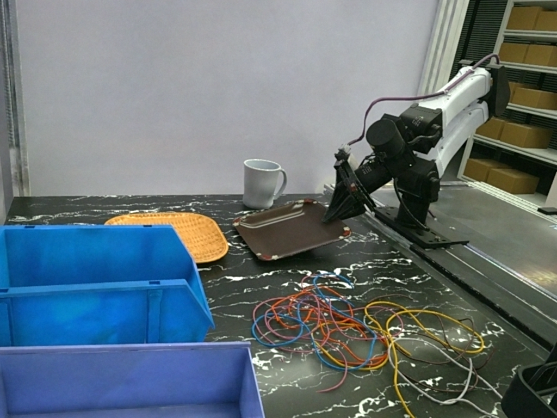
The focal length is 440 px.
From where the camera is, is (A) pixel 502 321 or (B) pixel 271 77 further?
(B) pixel 271 77

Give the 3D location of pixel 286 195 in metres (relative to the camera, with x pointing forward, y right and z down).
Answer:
(1.109, 0.020, -0.035)

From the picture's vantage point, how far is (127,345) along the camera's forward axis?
408 mm

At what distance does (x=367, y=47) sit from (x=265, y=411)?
978 mm

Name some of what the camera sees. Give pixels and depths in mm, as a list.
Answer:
- pale grey mug [254, 189]: 965 mm
- white cable [449, 403]: 498 mm
- blue cable [299, 318]: 587 mm
- dark brown tray [277, 229]: 868 mm

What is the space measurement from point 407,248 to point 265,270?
13.67 inches

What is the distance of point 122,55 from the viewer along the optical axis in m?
0.942

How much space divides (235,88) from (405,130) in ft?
1.472

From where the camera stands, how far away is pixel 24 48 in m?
0.870

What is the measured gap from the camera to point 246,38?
3.373 ft

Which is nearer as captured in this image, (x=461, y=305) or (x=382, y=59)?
(x=461, y=305)

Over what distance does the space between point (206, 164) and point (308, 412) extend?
755 millimetres

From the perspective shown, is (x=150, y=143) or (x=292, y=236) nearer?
(x=292, y=236)

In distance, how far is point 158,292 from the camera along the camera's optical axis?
447 mm

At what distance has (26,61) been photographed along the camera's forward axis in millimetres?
880

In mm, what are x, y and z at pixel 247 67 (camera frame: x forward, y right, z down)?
(1055, -74, -340)

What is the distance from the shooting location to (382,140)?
30.48 inches

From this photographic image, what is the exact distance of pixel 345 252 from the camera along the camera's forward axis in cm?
84.1
